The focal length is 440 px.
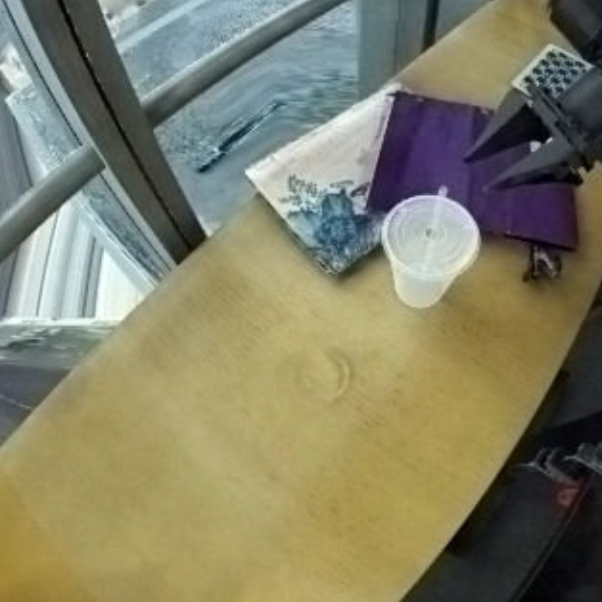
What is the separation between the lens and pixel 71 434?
1.646 feet

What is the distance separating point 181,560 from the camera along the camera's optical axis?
1.418 ft

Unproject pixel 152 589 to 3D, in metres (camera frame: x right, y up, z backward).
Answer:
(-0.180, -0.338, -0.420)

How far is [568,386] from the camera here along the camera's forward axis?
3.631 ft

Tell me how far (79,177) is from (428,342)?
0.436m

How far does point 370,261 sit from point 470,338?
0.510 ft

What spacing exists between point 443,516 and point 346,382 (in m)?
0.184

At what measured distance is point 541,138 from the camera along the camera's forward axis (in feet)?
1.223

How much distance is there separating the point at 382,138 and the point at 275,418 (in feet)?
1.347

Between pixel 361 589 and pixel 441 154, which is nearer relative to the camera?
pixel 361 589

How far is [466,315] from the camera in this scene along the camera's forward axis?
19.59 inches

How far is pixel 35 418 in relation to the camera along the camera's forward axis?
51.3 centimetres

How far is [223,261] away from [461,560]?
3.241 feet

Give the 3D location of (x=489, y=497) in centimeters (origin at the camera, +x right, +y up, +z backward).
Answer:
(45.0, -54.1, -100.8)

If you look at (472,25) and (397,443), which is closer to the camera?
(397,443)

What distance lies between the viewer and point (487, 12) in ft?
2.409

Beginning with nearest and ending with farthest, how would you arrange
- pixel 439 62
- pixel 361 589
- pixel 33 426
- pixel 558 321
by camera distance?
1. pixel 361 589
2. pixel 558 321
3. pixel 33 426
4. pixel 439 62

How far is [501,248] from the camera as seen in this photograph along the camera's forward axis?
0.523 m

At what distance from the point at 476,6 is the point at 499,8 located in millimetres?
249

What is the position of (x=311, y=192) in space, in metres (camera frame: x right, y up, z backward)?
(0.013, 0.144, -0.575)

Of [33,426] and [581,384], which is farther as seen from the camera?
[581,384]

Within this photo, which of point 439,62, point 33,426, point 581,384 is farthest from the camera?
point 581,384

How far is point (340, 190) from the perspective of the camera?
571 mm
